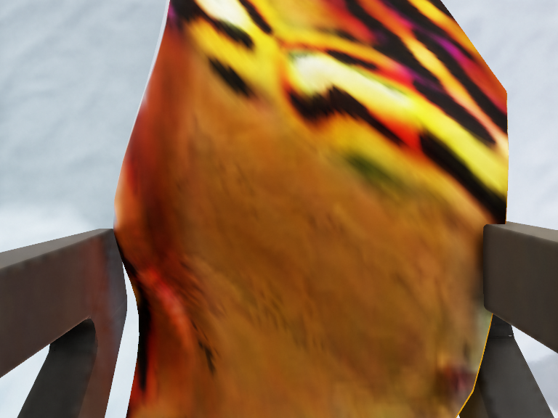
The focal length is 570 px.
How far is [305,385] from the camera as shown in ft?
0.235

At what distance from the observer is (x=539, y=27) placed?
0.162m

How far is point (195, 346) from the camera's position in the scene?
77 mm

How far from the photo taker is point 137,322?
0.488 ft

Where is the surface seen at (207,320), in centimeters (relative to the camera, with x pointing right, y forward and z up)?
(-0.9, 7.4, -1.4)

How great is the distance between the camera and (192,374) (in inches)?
3.08

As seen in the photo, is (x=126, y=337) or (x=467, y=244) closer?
(x=467, y=244)

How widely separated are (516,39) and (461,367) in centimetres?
12.5

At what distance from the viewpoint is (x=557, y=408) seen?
0.477 feet

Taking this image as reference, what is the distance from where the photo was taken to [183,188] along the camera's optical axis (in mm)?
67

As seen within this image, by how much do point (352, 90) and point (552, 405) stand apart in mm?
121

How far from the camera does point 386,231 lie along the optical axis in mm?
66

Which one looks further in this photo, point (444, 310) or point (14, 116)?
point (14, 116)

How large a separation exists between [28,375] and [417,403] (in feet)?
0.383

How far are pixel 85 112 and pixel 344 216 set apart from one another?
11.4 centimetres

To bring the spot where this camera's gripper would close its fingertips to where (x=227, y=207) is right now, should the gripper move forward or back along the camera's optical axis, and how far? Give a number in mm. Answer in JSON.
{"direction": "back", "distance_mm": 18}

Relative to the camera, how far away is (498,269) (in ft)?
0.201

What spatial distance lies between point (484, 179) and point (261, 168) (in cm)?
2.5

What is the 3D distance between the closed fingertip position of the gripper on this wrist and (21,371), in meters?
0.099

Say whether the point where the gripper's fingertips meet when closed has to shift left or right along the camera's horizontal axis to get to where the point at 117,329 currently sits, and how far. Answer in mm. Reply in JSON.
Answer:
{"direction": "left", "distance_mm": 23}

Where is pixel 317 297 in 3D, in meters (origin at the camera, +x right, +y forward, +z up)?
(0.005, 0.069, -0.011)

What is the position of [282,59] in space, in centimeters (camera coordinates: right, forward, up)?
(0.0, 6.4, 1.7)

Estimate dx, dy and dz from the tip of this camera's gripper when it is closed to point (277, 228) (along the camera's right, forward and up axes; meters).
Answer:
(0.000, -0.018, 0.006)

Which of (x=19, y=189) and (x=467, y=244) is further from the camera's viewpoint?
(x=19, y=189)
